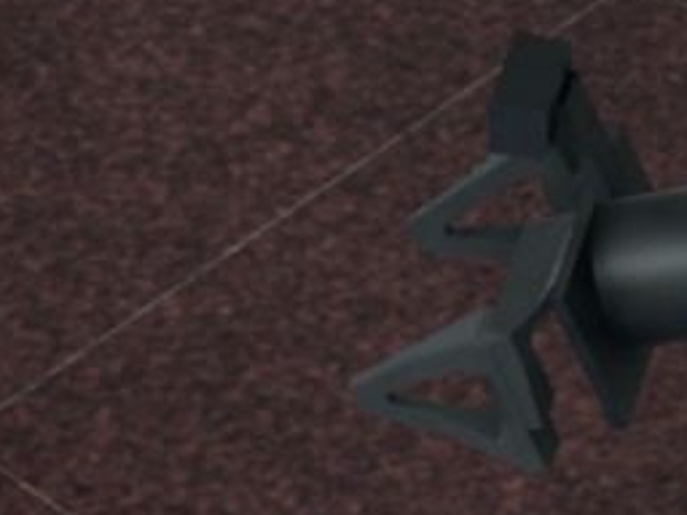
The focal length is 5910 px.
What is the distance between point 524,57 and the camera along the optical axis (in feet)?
7.125

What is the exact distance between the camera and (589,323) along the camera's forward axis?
218.4 centimetres

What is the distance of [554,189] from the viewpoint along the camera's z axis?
2.265 m

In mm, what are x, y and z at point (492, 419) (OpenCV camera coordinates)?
(56, 61, 2215)

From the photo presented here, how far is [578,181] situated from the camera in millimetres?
2260

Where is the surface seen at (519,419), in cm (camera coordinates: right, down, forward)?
(6.5, 6.0, 218.8)

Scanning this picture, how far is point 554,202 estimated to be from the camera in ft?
7.446

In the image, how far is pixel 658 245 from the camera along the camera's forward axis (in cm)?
218.5

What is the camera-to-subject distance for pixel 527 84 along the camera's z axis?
2.160 m

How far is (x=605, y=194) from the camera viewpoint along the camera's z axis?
7.161 feet

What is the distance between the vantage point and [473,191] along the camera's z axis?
227.4 cm

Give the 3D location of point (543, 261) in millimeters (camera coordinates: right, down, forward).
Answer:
(74, 1, 2195)
